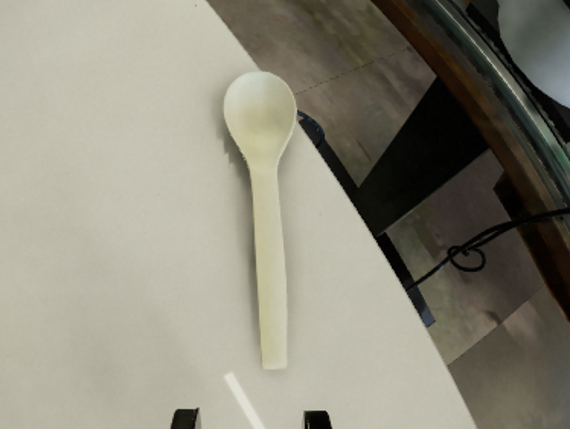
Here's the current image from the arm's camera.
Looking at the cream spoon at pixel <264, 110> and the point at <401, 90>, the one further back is the point at <401, 90>.
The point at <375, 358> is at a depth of 17.5 cm.
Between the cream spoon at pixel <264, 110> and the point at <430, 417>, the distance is 17.6 cm.
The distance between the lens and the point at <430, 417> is 16.9 cm.
